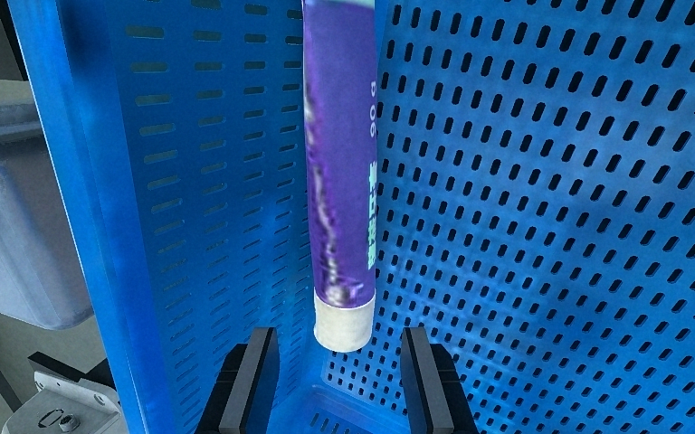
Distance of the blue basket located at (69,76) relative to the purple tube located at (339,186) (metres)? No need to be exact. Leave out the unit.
0.08
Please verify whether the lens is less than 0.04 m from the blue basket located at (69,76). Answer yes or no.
no
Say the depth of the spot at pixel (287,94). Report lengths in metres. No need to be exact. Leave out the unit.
0.13
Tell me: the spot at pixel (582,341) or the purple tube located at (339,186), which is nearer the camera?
purple tube located at (339,186)
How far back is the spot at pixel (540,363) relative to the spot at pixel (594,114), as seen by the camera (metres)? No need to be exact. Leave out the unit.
0.05
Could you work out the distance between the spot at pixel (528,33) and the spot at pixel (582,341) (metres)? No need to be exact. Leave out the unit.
0.13
